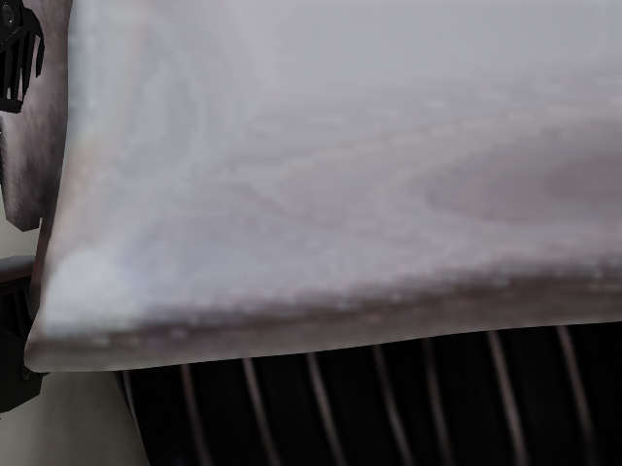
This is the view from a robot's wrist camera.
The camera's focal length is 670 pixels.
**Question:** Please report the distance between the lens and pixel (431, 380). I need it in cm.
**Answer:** 14.4

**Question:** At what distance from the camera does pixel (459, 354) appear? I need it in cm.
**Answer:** 14.5

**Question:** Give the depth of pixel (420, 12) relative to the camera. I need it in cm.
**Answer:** 13.5

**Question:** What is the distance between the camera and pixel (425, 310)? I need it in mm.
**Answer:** 107

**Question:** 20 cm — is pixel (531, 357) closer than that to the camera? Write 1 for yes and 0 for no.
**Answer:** 1

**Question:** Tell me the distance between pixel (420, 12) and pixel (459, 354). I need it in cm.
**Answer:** 7.2

